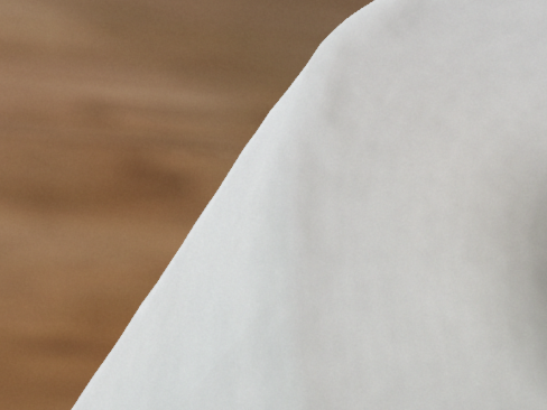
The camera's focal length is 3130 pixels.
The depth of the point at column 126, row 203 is 1.97 meters.
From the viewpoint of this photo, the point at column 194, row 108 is 2.03 meters away.
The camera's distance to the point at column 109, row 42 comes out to 2.04 meters.
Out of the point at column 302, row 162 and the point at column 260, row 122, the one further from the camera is the point at column 260, row 122.
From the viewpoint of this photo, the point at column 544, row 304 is 0.35 meters away.
